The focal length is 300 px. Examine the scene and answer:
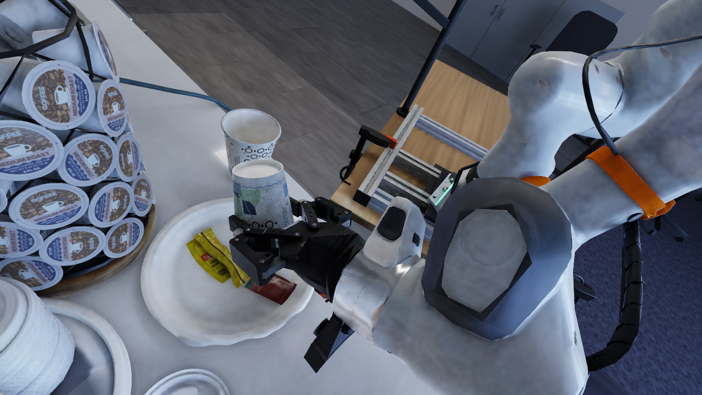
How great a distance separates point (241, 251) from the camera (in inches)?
11.87

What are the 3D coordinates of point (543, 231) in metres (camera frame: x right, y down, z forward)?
(0.117, 0.021, 0.182)

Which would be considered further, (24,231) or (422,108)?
(422,108)

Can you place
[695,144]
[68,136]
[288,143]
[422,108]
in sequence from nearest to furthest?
[695,144], [68,136], [422,108], [288,143]

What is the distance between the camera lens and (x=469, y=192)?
0.21 m

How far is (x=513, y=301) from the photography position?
0.603 ft

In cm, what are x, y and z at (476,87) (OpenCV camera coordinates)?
(60.9, -53.2, 145.2)

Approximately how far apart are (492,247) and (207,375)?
327mm

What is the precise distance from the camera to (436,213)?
69.0 centimetres

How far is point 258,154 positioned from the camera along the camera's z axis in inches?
18.16

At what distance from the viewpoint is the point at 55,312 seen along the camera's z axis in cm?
31.3

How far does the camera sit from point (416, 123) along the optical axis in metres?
1.03

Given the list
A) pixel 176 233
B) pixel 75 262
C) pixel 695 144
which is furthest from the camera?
pixel 176 233

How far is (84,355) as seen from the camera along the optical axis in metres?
0.30

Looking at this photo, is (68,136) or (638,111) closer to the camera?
(68,136)

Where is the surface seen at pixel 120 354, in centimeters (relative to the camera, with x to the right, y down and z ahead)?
(-23.0, 15.7, 29.9)

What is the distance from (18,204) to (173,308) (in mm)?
179

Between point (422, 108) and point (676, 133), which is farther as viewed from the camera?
point (422, 108)

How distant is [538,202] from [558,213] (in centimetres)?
1.3

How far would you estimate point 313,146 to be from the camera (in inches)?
79.30

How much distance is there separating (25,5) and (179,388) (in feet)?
1.27

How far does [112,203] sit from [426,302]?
1.055ft

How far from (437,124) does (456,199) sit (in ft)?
2.85
